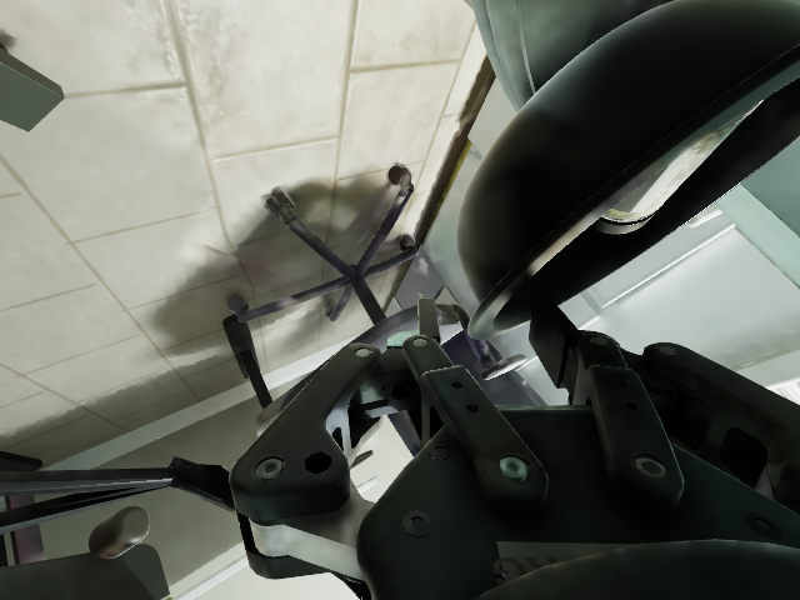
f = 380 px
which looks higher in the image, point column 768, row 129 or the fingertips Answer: point column 768, row 129
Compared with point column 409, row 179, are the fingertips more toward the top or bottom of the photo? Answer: bottom
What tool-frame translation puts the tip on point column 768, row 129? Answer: 131mm right / 78mm up / 41mm forward
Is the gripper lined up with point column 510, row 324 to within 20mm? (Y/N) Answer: N
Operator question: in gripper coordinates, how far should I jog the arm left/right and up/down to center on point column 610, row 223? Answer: 75mm right / 32mm up
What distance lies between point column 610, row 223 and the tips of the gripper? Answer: around 97mm
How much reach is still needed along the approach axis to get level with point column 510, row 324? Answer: around 38mm
